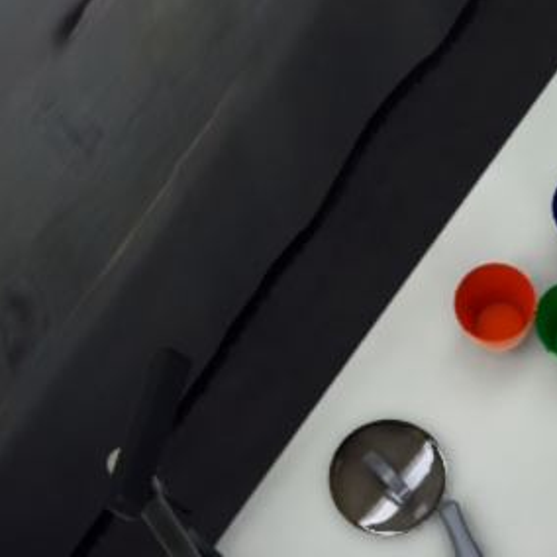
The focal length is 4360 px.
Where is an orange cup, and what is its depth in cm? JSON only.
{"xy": [481, 304], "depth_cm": 417.3}
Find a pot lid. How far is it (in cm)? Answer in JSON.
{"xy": [401, 457], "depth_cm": 412.4}
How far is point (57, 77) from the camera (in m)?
3.908
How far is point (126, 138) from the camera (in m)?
4.179
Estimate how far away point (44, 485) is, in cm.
457.2
